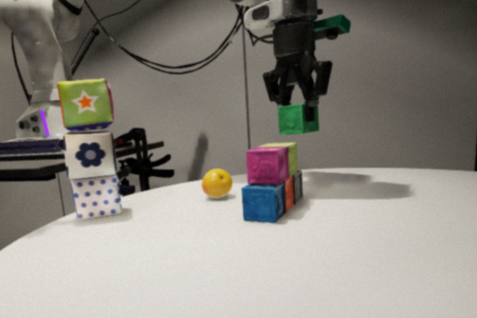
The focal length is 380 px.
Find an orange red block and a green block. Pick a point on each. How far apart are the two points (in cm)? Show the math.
Orange red block: at (289, 197), depth ~ 65.0 cm
Green block: at (286, 113), depth ~ 72.3 cm
Gap in the image plane ~ 15.9 cm
Depth gap = 72.3 - 65.0 = 7.3 cm
Straight-line distance = sqrt(gap in the image plane**2 + depth gap**2) = sqrt(15.9**2 + 7.3**2) = 17.5 cm
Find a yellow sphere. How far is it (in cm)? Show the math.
Pixel: (212, 186)
Opposite edges: (201, 183), (232, 183)
Span in the image = 232 - 201 = 31 px
Real span ~ 6.0 cm
Depth = focal length * real span / span in the image = 380 * 6.0 / 31 = 73.5 cm
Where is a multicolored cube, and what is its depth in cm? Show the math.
Pixel: (87, 110)
Opposite edges: (60, 107), (113, 102)
Span in the image = sqrt((113 - 60)**2 + (107 - 102)**2) = 53 px
Real span ~ 8.4 cm
Depth = focal length * real span / span in the image = 380 * 8.4 / 53 = 60.2 cm
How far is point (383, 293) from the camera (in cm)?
35.2
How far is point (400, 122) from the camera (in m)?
1.693
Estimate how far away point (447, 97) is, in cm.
161.5
